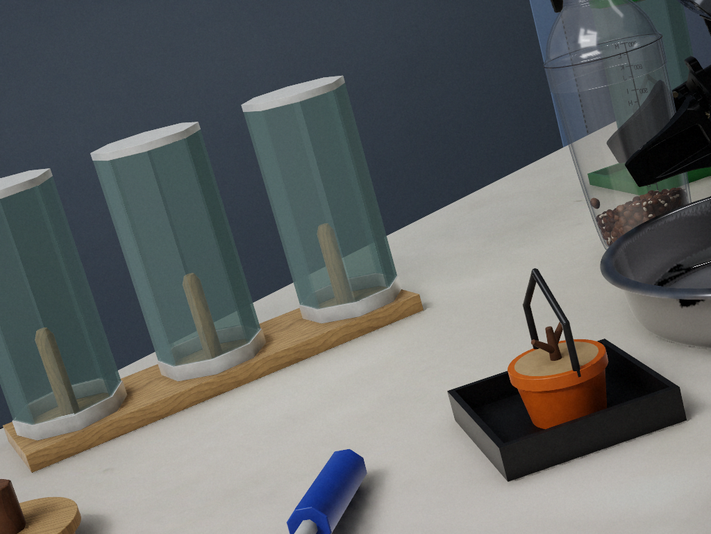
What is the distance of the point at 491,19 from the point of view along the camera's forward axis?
6.080ft

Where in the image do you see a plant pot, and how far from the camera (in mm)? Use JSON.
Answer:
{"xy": [569, 377], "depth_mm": 671}

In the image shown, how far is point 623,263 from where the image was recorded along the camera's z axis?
0.858 metres

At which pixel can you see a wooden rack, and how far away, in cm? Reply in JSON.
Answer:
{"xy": [155, 397], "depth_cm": 91.2}

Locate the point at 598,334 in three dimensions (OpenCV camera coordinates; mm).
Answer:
(163, 45, 833)

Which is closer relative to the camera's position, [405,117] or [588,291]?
[588,291]

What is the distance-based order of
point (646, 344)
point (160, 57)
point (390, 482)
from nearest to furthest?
point (390, 482), point (646, 344), point (160, 57)

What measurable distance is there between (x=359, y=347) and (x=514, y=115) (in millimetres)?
1017

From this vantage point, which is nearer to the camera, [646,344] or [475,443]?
[475,443]

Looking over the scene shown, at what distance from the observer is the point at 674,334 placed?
767 millimetres

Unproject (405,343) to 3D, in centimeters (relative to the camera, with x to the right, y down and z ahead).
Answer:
(3.7, 5.7, 92.4)

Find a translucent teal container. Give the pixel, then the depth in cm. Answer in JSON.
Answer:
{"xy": [182, 300], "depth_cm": 91.4}

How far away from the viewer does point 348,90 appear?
1.707 m

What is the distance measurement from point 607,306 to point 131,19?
84.6 centimetres

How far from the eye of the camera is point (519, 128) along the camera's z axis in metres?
1.895

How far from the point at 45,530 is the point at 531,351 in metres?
0.297

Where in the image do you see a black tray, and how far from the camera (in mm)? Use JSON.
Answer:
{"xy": [490, 415], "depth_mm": 733}

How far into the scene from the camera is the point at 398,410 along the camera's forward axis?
2.612ft

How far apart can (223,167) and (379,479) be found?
94.8cm

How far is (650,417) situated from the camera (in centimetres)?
66.2

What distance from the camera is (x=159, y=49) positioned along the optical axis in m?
1.538
